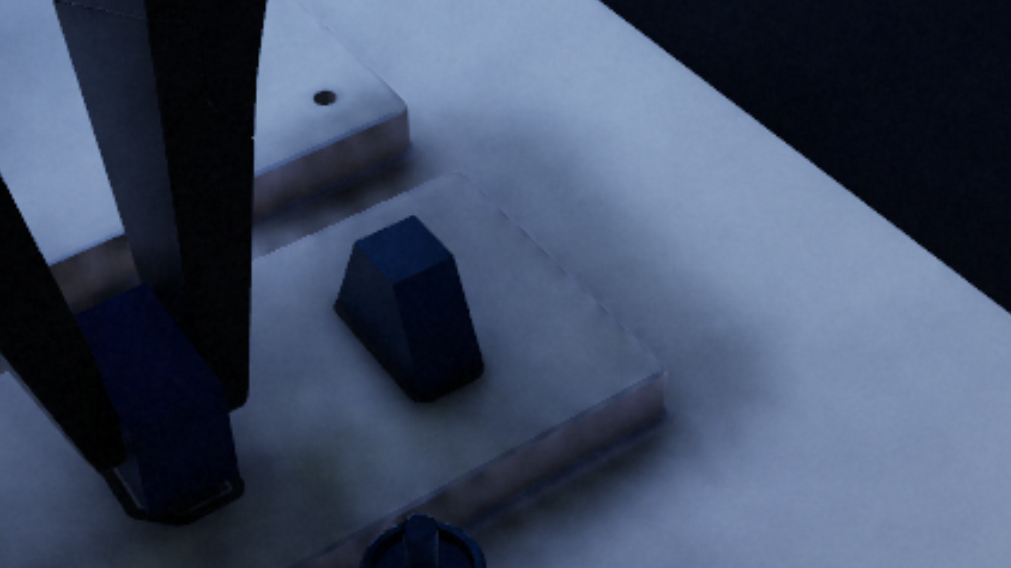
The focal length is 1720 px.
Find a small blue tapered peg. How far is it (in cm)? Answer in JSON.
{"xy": [422, 322], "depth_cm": 21.8}
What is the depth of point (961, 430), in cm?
22.3
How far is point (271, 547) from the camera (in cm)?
20.5
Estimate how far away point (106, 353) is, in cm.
20.5
